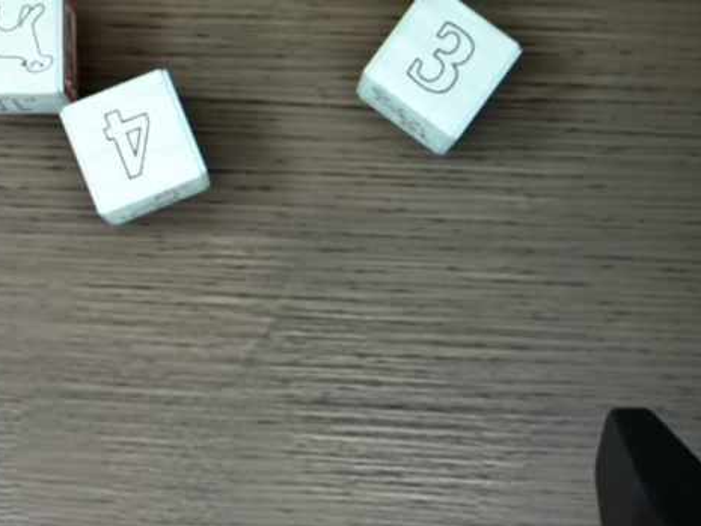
**Question:** Please work out how wide the white cube @ <151, 136> is. Reply in plain English.
**Answer:** The width of the white cube @ <151, 136> is 29 millimeters.

**Question:** How far back from the lens is the white cube @ <151, 136>? Reply in plain English.
**Answer:** The range from the camera to the white cube @ <151, 136> is 349 millimeters.

